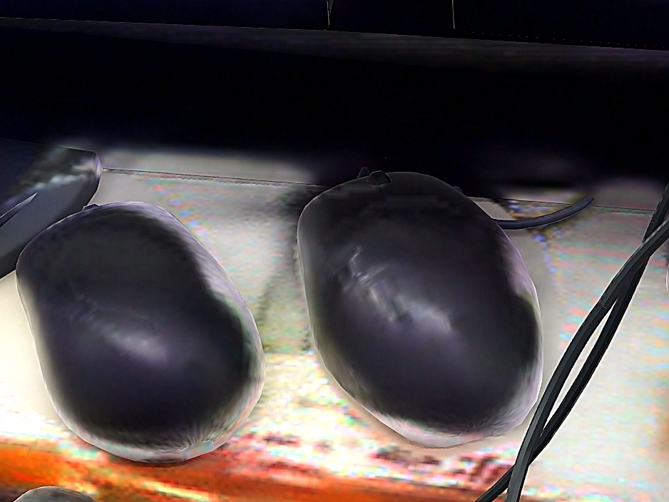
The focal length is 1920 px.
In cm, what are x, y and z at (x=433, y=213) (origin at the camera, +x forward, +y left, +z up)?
(54.1, -2.8, 1.1)

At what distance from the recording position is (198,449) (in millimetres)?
525

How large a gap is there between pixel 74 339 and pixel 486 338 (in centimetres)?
11.2

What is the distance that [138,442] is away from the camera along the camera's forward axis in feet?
1.708

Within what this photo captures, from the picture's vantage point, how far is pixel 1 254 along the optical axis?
58.5cm

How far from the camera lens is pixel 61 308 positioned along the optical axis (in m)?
0.533

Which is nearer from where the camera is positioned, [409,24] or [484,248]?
[484,248]

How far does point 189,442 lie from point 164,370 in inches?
0.83

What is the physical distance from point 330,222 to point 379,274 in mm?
35

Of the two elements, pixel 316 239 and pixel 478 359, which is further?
pixel 316 239

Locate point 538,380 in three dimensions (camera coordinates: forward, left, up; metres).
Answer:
(0.532, -0.056, -0.036)

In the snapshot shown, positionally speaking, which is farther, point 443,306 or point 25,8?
point 25,8

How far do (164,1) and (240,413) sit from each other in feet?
0.412

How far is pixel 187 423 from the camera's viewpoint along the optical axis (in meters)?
0.521

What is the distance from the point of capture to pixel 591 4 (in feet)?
1.826

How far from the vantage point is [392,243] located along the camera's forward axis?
1.748ft

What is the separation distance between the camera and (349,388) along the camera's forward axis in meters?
0.535

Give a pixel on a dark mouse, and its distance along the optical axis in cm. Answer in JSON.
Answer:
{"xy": [165, 386], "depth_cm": 51.9}
